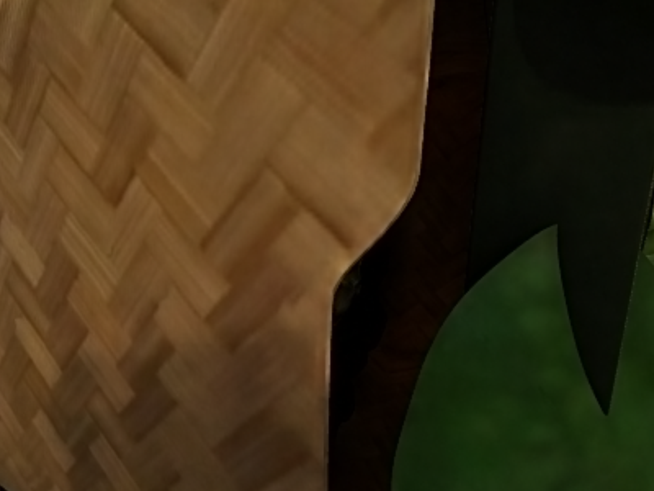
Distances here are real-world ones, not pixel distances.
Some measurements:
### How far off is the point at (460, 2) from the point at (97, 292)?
approximately 22.4 cm

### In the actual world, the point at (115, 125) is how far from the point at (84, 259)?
approximately 5.9 cm

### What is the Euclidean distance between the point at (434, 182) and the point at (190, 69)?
approximately 33.6 cm

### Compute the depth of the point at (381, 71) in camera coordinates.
approximately 8.7 cm

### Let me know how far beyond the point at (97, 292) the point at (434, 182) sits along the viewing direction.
approximately 26.5 cm

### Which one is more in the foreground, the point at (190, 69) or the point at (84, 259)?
the point at (190, 69)

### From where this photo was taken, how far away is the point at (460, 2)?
approximately 20.3 cm

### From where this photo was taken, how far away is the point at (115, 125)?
approximately 12.5 cm

